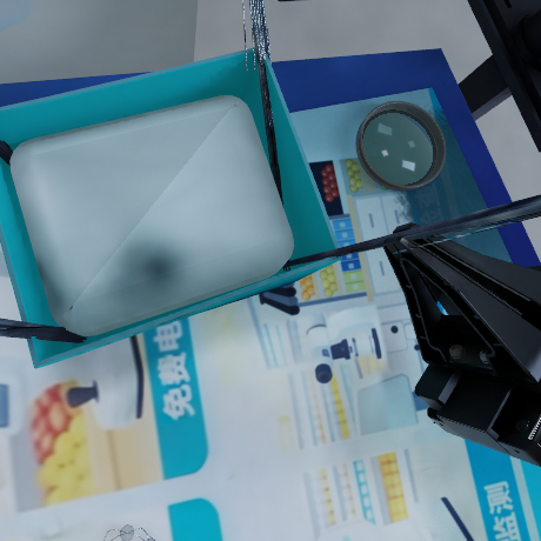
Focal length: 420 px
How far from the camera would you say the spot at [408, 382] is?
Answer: Its depth is about 39.8 centimetres.
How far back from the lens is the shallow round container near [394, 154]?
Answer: I'd estimate 42.9 centimetres.
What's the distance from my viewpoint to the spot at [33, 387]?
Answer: That's 32.2 centimetres.
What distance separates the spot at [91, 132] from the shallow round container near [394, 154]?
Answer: Just about 28.7 centimetres.
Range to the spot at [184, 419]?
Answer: 34.6 centimetres, roughly.
